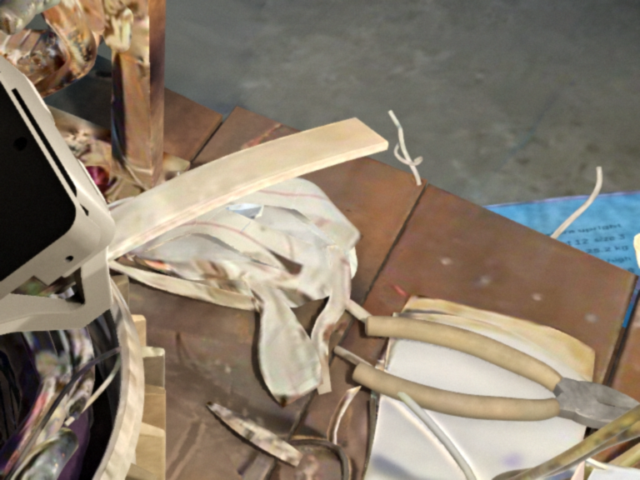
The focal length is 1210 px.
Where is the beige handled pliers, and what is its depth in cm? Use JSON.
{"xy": [593, 402], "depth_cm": 70.8}
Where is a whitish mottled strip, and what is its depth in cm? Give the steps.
Position in the image: (270, 444)
Opposite edges: (205, 403), (299, 460)
Size in pixels = sqrt((299 - 205)^2 + (460 - 403)^2) = 110 px
Real size ≈ 6.4 cm
Depth = focal length * real size / size in pixels = 1210 * 6.4 / 110 = 70.4 cm
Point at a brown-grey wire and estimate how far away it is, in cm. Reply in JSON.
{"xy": [301, 441], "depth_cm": 69.5}
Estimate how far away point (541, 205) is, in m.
1.93
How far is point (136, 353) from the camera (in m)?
0.53
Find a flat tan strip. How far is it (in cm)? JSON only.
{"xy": [279, 165], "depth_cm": 40.9}
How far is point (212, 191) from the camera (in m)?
0.40
